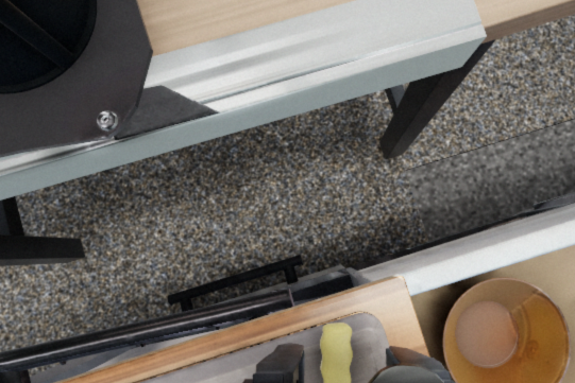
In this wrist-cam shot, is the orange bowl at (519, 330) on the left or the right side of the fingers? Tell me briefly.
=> The orange bowl at (519, 330) is positioned to the gripper's right.
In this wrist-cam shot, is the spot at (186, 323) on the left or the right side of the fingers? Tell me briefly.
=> The spot at (186, 323) is positioned to the gripper's left.
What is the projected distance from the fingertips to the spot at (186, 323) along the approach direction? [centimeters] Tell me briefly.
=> The along-axis distance from the fingertips to the spot at (186, 323) works out to 8.4 cm.
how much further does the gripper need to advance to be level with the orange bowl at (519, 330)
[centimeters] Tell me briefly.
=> The approach-axis offset between the TCP and the orange bowl at (519, 330) is 12.0 cm.
